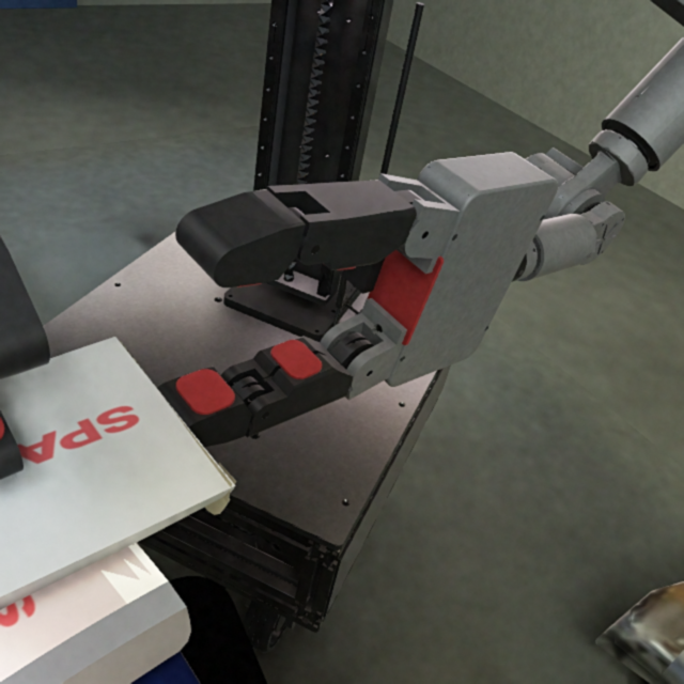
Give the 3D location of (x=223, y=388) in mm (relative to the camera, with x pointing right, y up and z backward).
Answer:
(-74, -29, -457)

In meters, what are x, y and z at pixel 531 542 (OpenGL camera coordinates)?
(0.360, -0.380, -1.375)

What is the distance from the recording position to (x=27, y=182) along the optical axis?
6.847 ft

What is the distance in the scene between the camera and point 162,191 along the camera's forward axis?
2.17 meters

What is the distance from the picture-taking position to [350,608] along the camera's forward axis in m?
1.21

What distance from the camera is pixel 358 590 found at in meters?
1.23

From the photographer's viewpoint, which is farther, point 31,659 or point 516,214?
point 516,214

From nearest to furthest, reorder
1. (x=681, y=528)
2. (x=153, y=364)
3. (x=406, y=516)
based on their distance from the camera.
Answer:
(x=153, y=364) → (x=406, y=516) → (x=681, y=528)

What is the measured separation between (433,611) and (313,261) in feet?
3.20

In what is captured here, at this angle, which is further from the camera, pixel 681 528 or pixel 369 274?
pixel 681 528

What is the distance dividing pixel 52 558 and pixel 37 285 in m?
1.53

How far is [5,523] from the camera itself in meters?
0.35

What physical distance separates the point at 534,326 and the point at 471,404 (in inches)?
15.96

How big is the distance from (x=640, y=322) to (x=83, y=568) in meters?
1.96

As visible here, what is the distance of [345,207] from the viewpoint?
414mm

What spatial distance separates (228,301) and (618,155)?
616mm

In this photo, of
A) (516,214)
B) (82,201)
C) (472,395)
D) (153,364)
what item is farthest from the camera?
(82,201)

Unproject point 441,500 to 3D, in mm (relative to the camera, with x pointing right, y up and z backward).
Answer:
(196, -311, -1418)

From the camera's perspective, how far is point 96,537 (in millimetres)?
352

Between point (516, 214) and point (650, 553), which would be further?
point (650, 553)

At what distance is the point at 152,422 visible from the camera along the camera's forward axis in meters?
0.41

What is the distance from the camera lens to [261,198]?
393 millimetres

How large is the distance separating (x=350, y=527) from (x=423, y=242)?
456 mm
